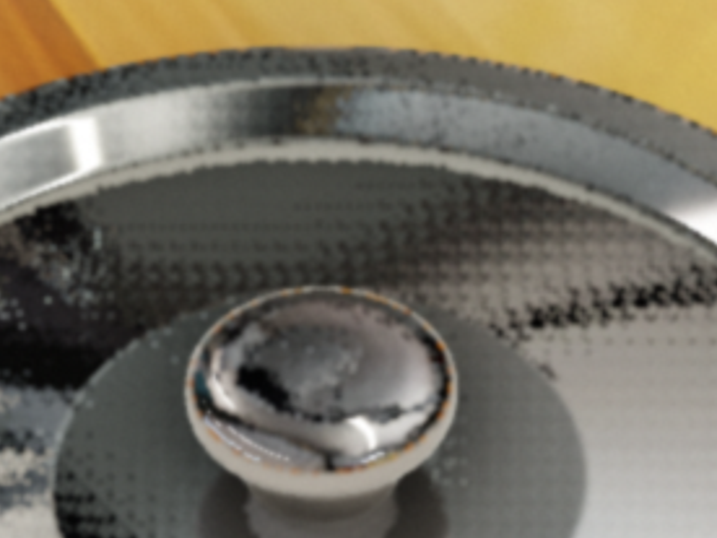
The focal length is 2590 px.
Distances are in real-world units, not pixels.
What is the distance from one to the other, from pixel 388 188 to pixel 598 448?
0.04m

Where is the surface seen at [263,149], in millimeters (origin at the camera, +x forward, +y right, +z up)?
(211, -8, 10)

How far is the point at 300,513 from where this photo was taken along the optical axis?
0.572 ft

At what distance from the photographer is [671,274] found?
0.650ft

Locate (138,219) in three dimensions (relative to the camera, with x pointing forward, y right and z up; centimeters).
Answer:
(20.2, -1.7, 0.4)

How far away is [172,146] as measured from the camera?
0.690 feet

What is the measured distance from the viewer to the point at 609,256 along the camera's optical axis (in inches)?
7.85

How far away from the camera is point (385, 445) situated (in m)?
0.17

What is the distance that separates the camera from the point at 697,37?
224 mm

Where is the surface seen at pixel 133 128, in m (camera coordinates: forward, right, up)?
(0.210, -0.018, 0.011)

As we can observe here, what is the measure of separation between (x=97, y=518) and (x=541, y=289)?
40mm

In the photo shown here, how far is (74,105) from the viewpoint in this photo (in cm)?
21.0

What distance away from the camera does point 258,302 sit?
0.581 ft

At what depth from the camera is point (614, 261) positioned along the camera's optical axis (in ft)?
0.65
